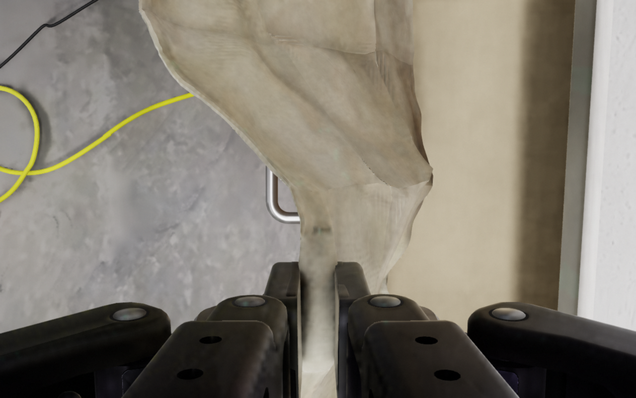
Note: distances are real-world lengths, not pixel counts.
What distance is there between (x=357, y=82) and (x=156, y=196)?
3.068 feet

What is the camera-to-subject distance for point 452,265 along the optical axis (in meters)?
0.444

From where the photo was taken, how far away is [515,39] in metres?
0.427

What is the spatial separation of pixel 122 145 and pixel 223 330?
1.116m

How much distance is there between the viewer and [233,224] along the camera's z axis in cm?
114.2

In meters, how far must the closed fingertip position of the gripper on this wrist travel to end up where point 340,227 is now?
0.040

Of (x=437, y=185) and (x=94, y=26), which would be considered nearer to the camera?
(x=437, y=185)

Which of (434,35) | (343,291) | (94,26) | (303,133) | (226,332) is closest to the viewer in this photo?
(226,332)

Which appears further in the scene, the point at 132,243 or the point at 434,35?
the point at 132,243

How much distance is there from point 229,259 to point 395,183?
0.963m

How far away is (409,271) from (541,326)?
365 mm

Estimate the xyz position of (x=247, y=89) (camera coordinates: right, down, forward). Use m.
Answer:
(-0.022, -0.035, 0.183)

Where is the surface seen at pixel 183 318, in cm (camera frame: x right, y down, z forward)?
(-27.0, 23.9, 115.9)

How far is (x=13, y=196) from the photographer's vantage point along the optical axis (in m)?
1.115

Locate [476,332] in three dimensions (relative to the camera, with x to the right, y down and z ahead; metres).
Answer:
(0.024, 0.020, 0.086)

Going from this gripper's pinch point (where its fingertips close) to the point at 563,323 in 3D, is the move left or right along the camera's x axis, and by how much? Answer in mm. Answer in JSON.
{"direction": "right", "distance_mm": 35}

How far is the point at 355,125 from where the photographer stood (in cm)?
23.0

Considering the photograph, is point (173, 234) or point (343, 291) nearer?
point (343, 291)

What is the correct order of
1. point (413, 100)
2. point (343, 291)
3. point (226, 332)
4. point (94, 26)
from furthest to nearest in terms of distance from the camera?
point (94, 26), point (413, 100), point (343, 291), point (226, 332)

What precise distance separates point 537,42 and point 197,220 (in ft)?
2.723

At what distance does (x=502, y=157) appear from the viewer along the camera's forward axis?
0.437m

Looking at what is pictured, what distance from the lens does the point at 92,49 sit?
3.580ft

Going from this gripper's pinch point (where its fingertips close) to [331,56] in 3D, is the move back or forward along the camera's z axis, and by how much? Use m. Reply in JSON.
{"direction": "forward", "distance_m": 0.108}

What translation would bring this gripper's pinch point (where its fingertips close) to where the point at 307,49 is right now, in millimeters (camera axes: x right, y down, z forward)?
(-4, -86, 98)

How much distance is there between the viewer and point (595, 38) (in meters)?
0.275

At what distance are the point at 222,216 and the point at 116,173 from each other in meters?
0.220

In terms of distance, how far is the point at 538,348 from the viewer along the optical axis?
0.079 metres
